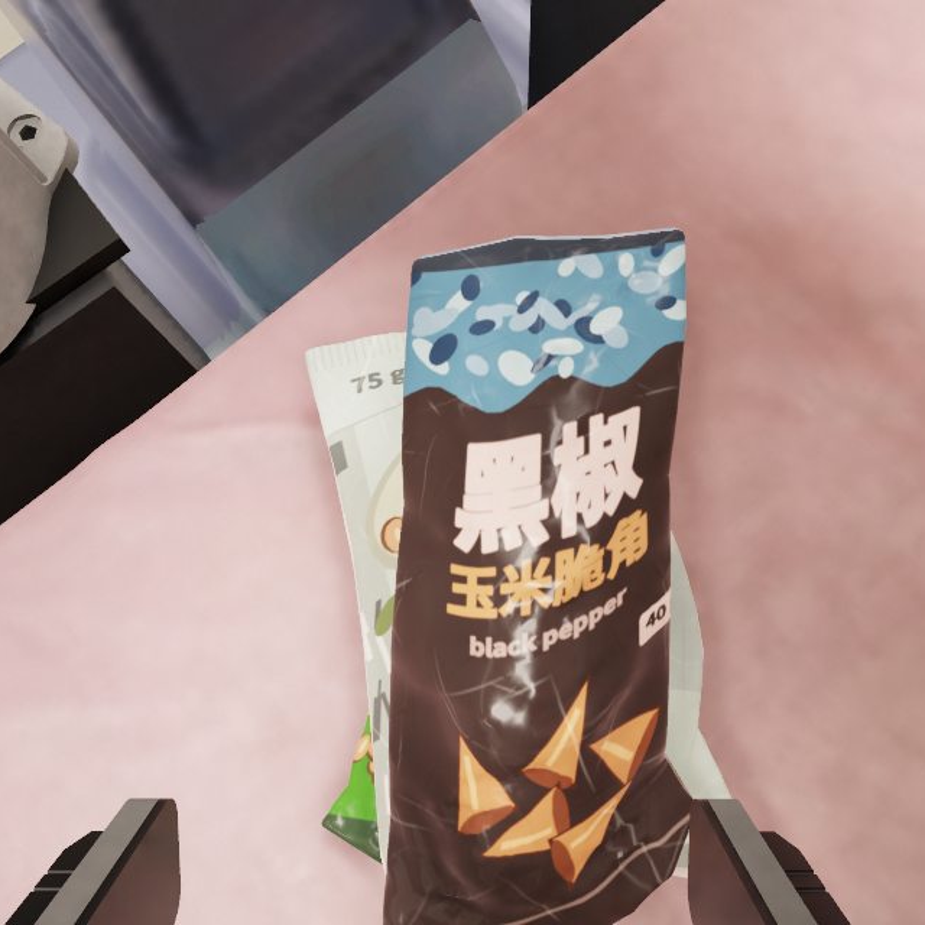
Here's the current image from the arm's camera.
Q1. Teleop check — nudging the hand 97 millimeters forward, would it still be short of the spot at (554, 613)? Reply YES or NO.
A1. NO

Q2. The spot at (648, 399): still ahead of the fingertips after they advance 170 millimeters in the direction they face? Reply YES or NO.
A2. NO

Q3. how much do we translate the arm in the plane perpendicular to the gripper's axis to target the spot at (648, 399)
A3. right: 57 millimeters and up: 70 millimeters

